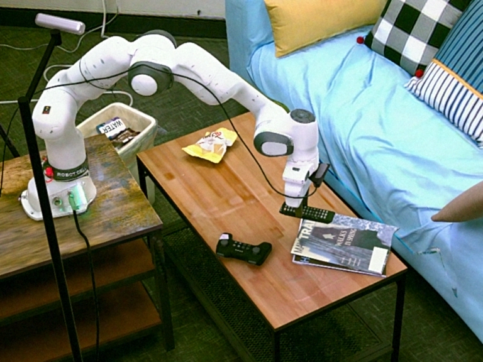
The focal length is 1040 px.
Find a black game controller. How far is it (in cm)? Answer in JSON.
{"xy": [246, 254], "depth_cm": 302.9}
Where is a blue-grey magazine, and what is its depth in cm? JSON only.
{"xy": [353, 246], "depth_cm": 307.9}
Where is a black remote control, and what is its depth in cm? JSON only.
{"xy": [313, 216], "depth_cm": 303.6}
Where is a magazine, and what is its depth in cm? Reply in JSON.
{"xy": [310, 263], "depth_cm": 303.8}
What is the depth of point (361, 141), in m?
3.505
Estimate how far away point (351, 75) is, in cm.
378.1
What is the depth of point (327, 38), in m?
3.934
